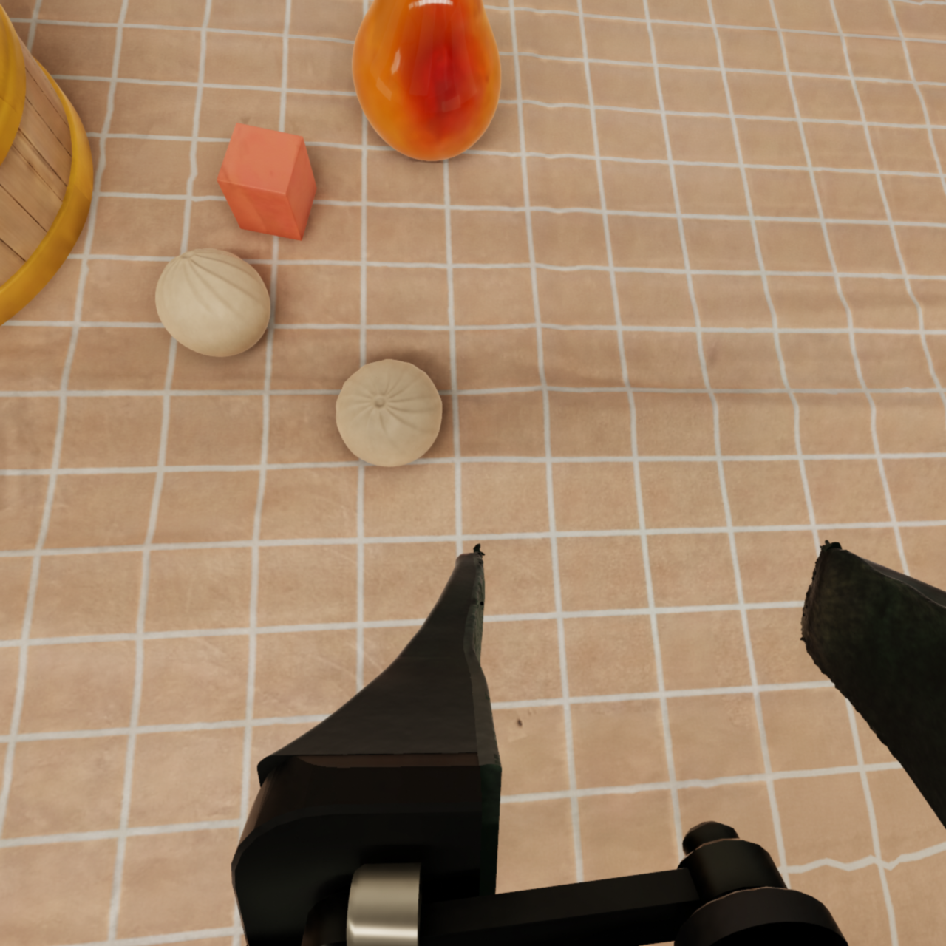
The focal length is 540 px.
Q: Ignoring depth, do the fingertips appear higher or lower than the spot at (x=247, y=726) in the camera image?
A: The fingertips are higher in the camera image.
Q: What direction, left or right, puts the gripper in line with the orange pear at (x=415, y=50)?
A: That's left.
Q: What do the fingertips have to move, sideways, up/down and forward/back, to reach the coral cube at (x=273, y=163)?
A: The move is 5.2 inches to the left, 4.4 inches up and 8.2 inches forward.
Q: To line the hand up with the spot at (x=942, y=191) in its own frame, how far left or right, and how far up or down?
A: Aligning the claw with the spot at (x=942, y=191) in the gripper's frame takes 11.1 inches to the right and 4.3 inches up.
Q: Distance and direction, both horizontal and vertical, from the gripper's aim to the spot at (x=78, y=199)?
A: Move 9.4 inches to the left and 3.8 inches up to align with the spot at (x=78, y=199).
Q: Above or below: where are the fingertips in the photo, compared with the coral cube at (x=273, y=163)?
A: The fingertips appear below the coral cube at (x=273, y=163) in the photo.
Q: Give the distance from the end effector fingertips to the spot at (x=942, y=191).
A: The fingertips are 16.5 inches from the spot at (x=942, y=191).
